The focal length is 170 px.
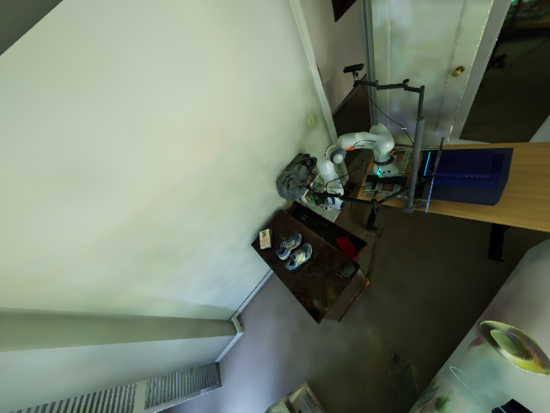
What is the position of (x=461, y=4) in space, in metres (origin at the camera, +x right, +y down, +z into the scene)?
(1.280, -1.387, 1.188)

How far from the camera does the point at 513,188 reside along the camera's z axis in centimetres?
104.3

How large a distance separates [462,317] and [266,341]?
181.4 centimetres

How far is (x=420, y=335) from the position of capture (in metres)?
1.426

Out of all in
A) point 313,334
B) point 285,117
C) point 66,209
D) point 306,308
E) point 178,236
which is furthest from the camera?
point 313,334

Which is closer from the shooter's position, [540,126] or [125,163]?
[125,163]

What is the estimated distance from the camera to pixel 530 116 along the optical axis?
1.455m

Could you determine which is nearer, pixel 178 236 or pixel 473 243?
pixel 178 236

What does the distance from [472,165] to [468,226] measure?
1.019 metres

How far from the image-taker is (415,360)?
1374mm

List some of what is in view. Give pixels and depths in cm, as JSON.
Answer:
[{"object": "dark blue case", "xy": [496, 163], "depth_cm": 95.4}, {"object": "dark grey jacket", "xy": [301, 167], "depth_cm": 157.0}, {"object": "dark blue rectangular slab", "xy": [467, 169], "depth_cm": 98.8}, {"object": "sneaker", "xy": [286, 249], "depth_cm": 143.6}]

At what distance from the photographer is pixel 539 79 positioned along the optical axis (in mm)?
1282

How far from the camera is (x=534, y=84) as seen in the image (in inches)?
51.71

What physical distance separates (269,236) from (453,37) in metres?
2.150

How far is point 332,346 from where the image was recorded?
65.67 inches

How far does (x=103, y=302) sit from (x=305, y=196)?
185.9 cm

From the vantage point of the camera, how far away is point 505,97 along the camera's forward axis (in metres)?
1.466

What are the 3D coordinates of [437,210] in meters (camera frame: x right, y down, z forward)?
(1.108, 0.026, 1.174)
